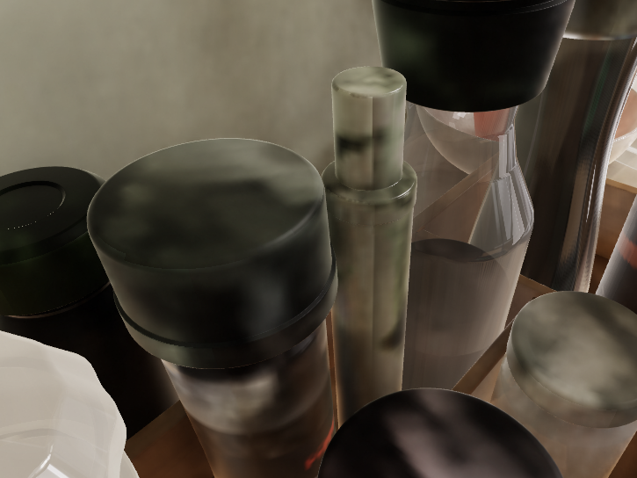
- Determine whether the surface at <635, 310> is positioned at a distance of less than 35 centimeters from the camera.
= Yep.
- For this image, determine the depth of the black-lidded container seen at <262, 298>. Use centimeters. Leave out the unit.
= 10.8
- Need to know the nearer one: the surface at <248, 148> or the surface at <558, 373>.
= surface at <248, 148>
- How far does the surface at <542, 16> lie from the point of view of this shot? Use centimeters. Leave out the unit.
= 12.8
